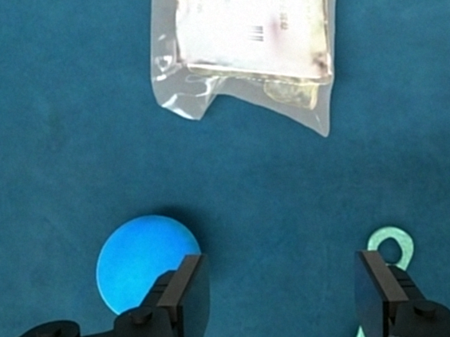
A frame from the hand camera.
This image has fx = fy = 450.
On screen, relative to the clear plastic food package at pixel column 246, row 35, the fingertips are lower.
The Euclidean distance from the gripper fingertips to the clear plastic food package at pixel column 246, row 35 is 16.0 cm.
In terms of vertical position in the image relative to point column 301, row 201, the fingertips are further down.
